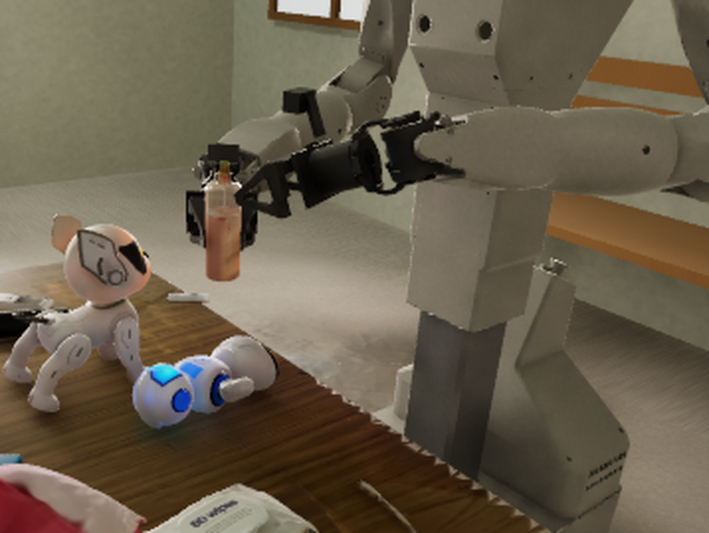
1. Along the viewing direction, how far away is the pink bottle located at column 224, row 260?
1001 mm
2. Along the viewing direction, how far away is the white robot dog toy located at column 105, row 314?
883 mm
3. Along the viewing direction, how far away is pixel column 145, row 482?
745 mm
